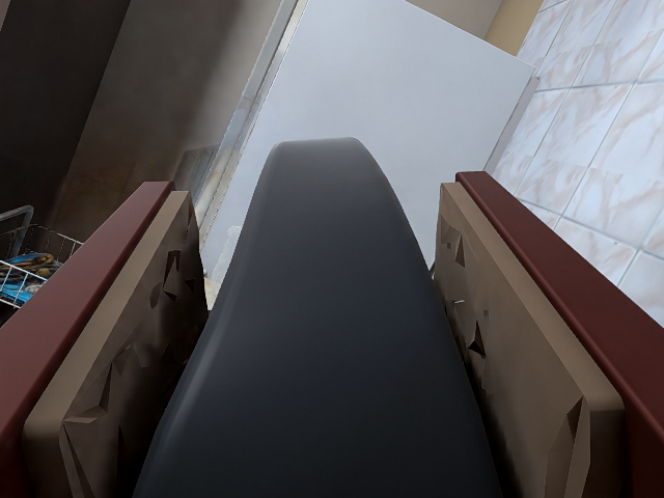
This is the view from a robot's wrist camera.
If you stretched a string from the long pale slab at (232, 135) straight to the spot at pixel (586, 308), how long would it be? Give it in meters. It comes to 1.15 m.
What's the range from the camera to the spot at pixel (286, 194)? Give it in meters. It's about 0.07 m away.
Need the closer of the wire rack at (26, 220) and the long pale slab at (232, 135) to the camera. the long pale slab
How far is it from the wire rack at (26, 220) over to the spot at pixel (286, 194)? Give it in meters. About 1.50 m, straight-line.
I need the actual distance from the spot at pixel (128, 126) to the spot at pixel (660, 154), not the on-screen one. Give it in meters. Roughly 1.52 m.
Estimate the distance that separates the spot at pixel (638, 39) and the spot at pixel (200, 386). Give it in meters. Approximately 0.96 m.
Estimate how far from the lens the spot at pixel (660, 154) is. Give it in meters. Roughly 0.67 m.
